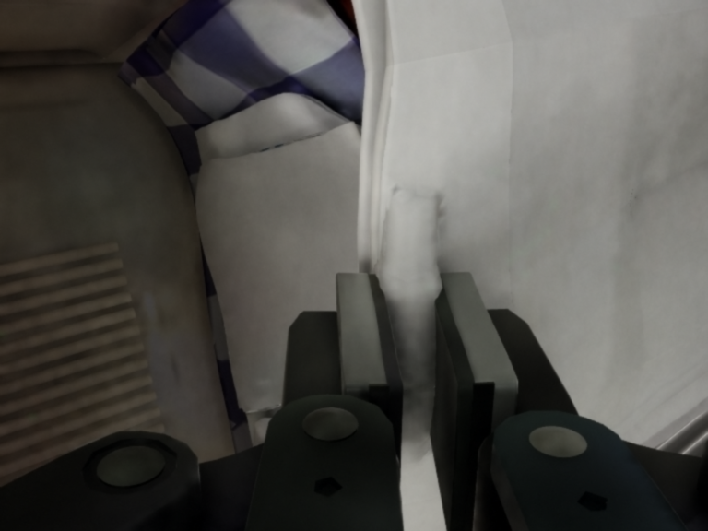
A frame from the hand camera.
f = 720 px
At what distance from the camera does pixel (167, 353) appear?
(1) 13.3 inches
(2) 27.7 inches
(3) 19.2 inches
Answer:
3
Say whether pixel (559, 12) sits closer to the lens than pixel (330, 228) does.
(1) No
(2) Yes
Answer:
2
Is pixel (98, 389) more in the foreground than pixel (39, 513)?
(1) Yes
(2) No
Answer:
2
